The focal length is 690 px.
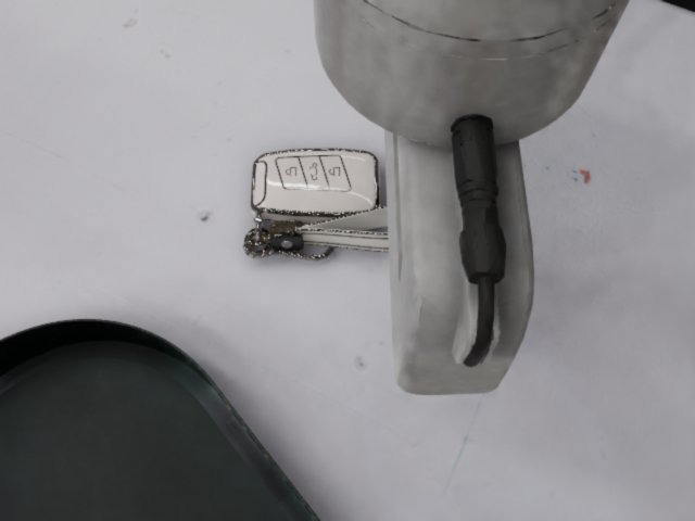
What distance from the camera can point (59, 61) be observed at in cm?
41.2

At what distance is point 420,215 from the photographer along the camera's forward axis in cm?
19.4

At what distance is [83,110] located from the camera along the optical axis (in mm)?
398

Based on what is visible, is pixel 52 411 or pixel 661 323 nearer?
pixel 52 411

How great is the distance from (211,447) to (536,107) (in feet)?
0.71

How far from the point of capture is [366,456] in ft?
1.05

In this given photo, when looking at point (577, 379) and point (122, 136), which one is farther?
point (122, 136)

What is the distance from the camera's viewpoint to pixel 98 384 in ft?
1.08

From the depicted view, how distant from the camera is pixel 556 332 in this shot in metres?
0.35

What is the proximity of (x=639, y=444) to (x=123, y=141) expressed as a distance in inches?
12.24

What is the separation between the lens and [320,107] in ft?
1.31

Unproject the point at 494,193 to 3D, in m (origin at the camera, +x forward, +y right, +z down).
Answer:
(0.180, 0.038, -0.017)

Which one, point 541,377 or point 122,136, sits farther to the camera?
point 122,136

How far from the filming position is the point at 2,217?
36.9 cm

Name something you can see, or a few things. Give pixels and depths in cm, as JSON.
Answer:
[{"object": "white key fob", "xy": [317, 180], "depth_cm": 36.1}]

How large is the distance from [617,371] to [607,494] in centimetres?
5.9

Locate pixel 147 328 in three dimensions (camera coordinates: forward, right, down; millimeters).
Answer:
(345, -100, 34)
